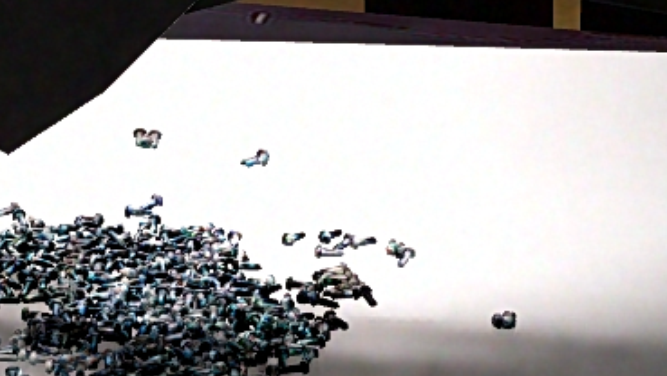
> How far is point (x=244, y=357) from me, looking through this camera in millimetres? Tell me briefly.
Maybe 894 mm.
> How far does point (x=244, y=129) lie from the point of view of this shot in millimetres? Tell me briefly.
It's about 1013 mm away.
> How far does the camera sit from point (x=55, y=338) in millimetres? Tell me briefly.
905 mm or so.
